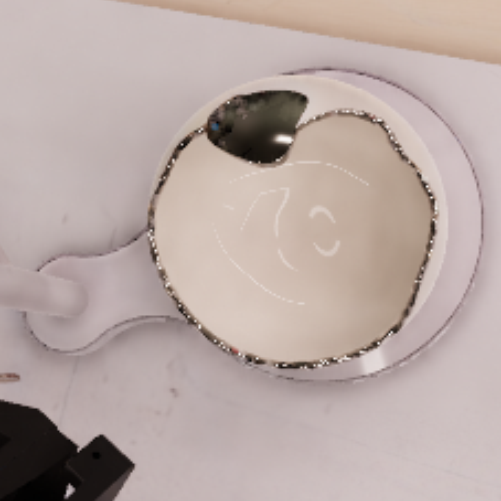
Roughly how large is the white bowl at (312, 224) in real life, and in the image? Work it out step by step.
True span ≈ 13.8 cm
Edge pixels: (147, 222), (447, 222)
Span in the image = 447 − 147 = 300 px
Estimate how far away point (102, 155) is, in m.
0.517
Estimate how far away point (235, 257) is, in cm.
45.9
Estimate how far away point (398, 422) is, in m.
0.442
